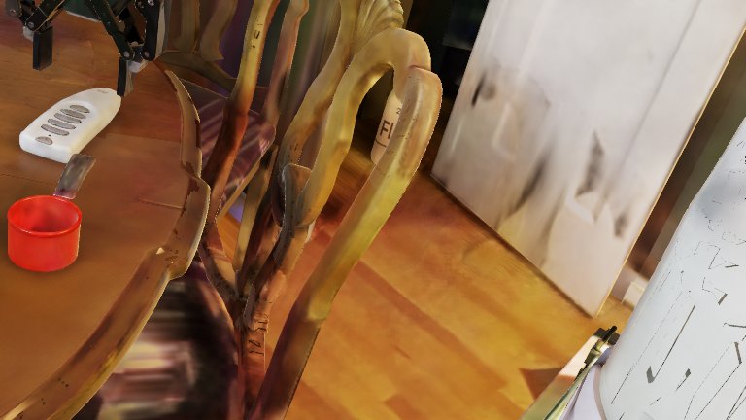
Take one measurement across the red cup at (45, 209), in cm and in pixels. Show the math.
True size: about 5.0 cm
Edge pixels: (13, 203), (81, 217)
Size in the image = sqrt((81 - 13)^2 + (217 - 203)^2) = 69 px
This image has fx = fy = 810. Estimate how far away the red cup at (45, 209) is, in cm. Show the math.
Distance = focal length * true size / size in the image = 810 * 5.0 / 69 = 58.7 cm
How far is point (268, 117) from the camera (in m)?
1.564
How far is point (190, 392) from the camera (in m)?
0.931
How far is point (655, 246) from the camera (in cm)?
209.1
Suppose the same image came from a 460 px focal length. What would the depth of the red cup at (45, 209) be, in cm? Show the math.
Distance = focal length * true size / size in the image = 460 * 5.0 / 69 = 33.3 cm
